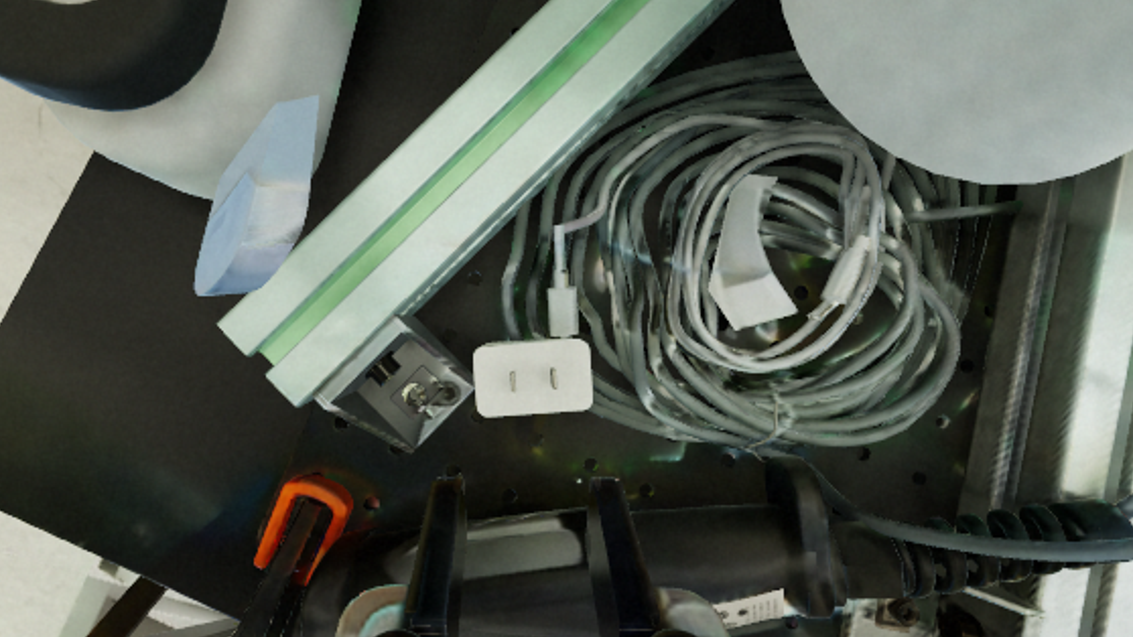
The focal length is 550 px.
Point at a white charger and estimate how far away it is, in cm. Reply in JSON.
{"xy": [567, 370], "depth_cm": 17.7}
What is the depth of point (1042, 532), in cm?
16.7
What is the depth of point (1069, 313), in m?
0.193
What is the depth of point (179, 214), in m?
0.241
